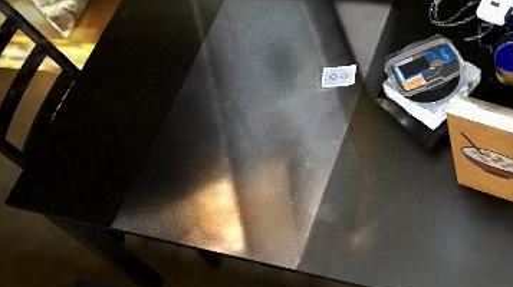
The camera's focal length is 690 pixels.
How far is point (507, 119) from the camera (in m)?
1.287
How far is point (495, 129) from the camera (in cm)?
131.2
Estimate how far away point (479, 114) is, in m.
1.312
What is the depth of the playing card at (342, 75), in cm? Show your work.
Real size ≈ 8.4 cm
Opposite edges: (323, 77), (354, 74)
Size in the image = √((354 − 323)² + (77 − 74)²) = 31 px
Distance from the camera = focal length × real size ÷ size in the image = 690 × 8.4 ÷ 31 = 187.0 cm
